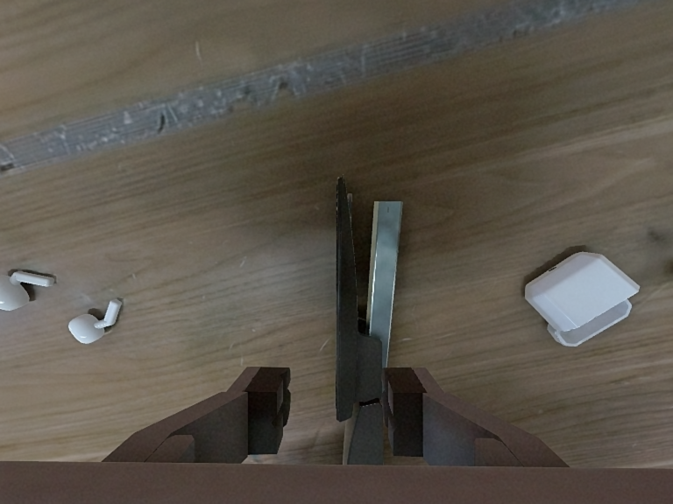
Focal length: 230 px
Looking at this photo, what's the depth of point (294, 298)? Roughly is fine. Approx. 17 centimeters.
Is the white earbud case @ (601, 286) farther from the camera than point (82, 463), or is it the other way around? The white earbud case @ (601, 286).
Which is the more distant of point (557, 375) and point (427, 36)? Point (557, 375).
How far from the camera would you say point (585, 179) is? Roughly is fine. Approx. 15 centimeters.
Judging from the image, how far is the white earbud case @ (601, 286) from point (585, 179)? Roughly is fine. Approx. 7 centimeters.
